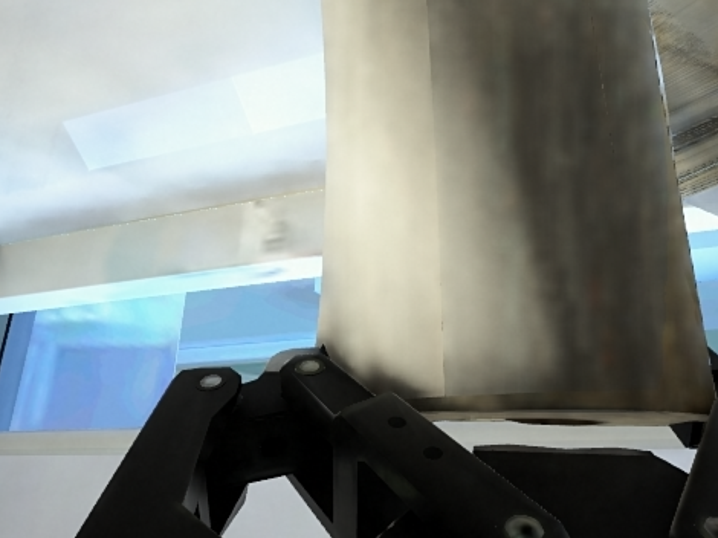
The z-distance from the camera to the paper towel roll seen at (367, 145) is 12.5 cm.
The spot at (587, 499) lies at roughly 8.3 cm from the camera.
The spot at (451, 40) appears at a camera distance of 11.9 cm.
